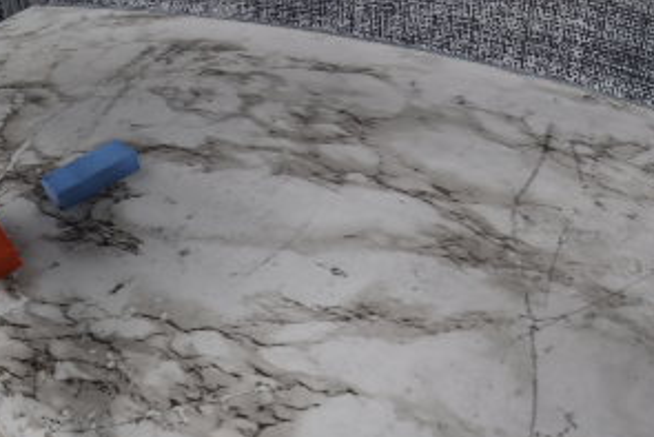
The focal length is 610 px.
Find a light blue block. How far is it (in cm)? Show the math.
Location: (100, 169)
Opposite edges: (48, 196), (134, 150)
Span in pixels = √((134 - 48)² + (196 - 150)²) = 98 px
True span ≈ 6.3 cm
Distance = focal length × true span / span in pixels = 610 × 6.3 / 98 = 39.2 cm
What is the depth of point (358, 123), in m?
0.416
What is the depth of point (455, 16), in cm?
50.9
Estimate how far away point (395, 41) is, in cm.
55.5
